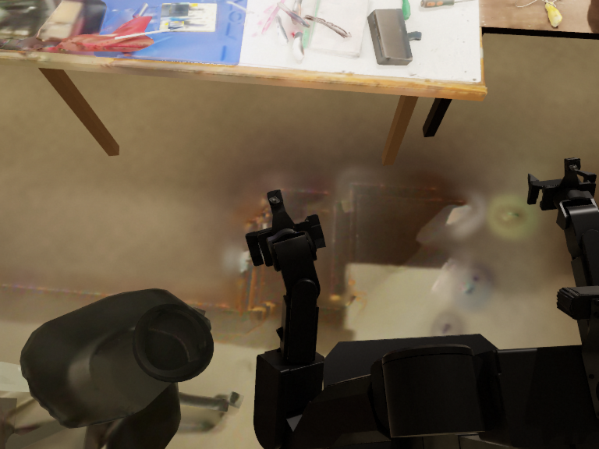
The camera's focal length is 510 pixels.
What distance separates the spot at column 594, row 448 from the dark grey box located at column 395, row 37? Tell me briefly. Straight line: 1.08 metres.
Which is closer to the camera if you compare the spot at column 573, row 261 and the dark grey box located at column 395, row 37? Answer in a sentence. The spot at column 573, row 261 is nearer.
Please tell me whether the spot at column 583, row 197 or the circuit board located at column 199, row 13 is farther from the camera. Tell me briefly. Probably the circuit board located at column 199, row 13.
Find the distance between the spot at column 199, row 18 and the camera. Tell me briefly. 1.43 metres, roughly.
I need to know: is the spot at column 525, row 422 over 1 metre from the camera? no
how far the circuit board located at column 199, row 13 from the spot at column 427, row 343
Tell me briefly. Straight line: 1.26 metres.
